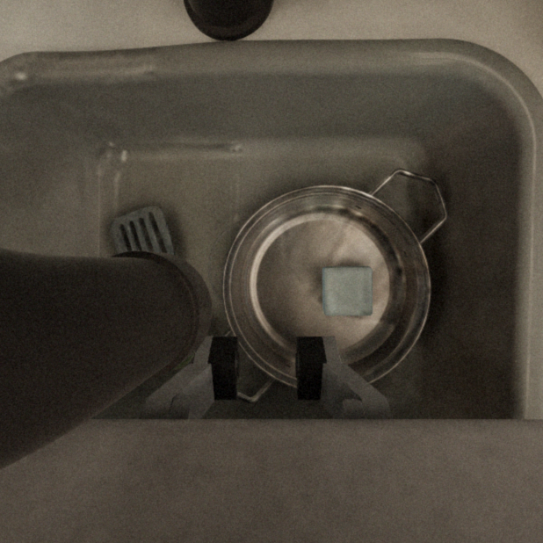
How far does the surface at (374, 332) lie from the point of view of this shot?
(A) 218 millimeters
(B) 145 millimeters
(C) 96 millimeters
(A)
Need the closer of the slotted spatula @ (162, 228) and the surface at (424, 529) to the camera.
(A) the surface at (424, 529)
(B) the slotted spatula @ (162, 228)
(A)
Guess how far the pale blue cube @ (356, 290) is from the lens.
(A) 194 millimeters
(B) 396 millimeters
(A)
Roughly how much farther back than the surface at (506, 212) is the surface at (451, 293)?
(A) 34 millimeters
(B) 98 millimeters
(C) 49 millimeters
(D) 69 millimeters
(A)
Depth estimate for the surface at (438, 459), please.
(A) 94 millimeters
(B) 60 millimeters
(A)
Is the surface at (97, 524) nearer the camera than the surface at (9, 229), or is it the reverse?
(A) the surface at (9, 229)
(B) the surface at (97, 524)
(B)
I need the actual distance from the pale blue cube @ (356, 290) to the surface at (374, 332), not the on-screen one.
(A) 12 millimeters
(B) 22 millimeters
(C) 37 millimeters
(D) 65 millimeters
(C)
